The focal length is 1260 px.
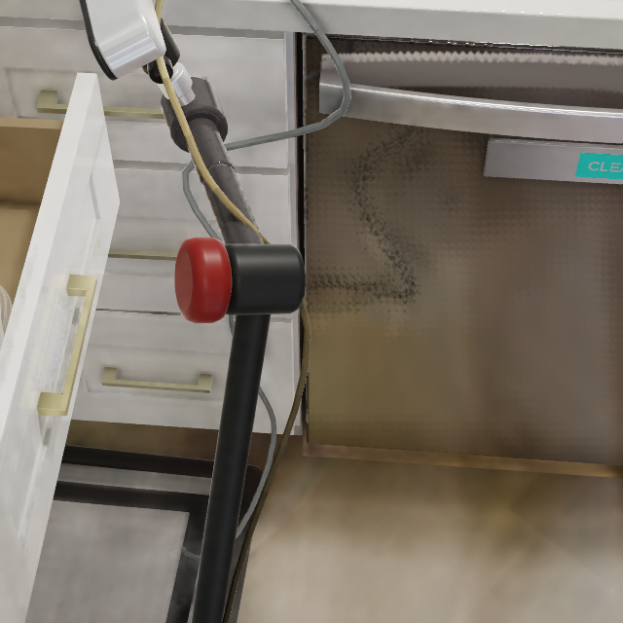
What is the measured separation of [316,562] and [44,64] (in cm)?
87.4

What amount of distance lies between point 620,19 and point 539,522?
3.021ft

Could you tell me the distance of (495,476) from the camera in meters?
1.931

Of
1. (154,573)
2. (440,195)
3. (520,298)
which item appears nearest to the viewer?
(440,195)

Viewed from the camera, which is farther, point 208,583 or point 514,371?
point 514,371

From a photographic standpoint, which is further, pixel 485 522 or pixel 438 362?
pixel 485 522

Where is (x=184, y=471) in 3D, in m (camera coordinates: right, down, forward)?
(-0.194, 0.244, 1.925)

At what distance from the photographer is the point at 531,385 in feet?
5.515

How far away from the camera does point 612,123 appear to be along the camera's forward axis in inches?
48.86

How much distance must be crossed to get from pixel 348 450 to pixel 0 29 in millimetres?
906

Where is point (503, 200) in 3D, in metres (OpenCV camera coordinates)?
(0.214, -0.124, 1.403)

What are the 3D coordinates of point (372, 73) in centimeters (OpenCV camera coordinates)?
(6.1, -24.0, 127.3)

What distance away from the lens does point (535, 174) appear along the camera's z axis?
135.9 centimetres

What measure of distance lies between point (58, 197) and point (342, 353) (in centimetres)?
62.3

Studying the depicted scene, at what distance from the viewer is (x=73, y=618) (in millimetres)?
1780

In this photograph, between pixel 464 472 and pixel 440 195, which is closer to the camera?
pixel 440 195

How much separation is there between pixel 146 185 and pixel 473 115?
0.391 m

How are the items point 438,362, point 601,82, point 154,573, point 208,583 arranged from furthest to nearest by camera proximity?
point 154,573
point 438,362
point 601,82
point 208,583

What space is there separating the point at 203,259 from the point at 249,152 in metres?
0.710

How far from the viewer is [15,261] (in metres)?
1.260

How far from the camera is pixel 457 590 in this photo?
181.6 centimetres

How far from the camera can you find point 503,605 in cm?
180.2

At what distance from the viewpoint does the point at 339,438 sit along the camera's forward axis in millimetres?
1824
